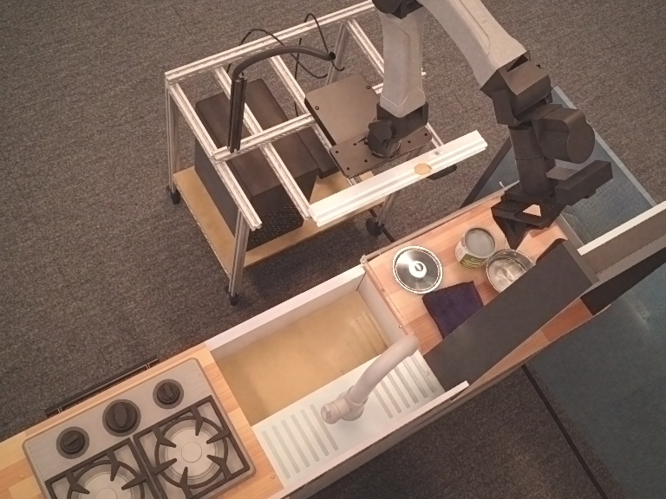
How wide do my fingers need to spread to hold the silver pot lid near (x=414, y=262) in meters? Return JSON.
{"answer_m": 0.10}
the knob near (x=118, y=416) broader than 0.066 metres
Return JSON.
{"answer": false}
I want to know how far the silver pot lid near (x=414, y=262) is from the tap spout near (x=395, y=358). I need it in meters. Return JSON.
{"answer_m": 0.35}
